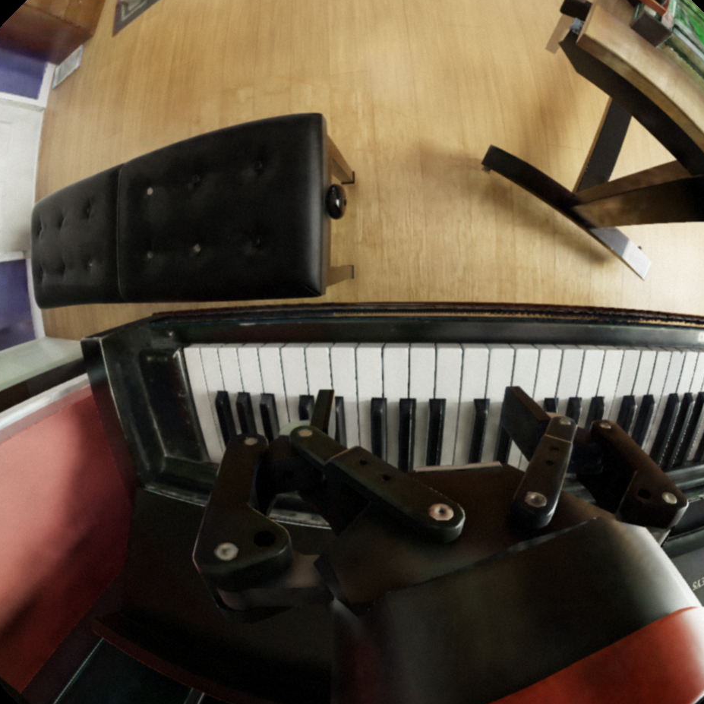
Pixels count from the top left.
distance camera the surface at (x=361, y=550)
1) 4.5 cm 2) 6.7 cm
=> 2
Depth reading at the white key at (x=228, y=352)?
1) 19.9 cm 2) 32.1 cm
=> 2
What is the depth value of the piano bench at (x=253, y=240)?
1) 84.5 cm 2) 55.9 cm 3) 127.6 cm
=> 2
Check whether the distance from the camera to the surface at (x=373, y=238) exceeds 50 cm.
1) No 2) Yes
=> 2
Compute the depth of the surface at (x=459, y=83) in camera coordinates.
1) 79.2 cm 2) 256.8 cm 3) 142.6 cm
=> 1
How far does the camera sit from the surface at (x=156, y=461)?
1) 12.8 cm 2) 21.5 cm 3) 36.0 cm 4) 7.6 cm
=> 3
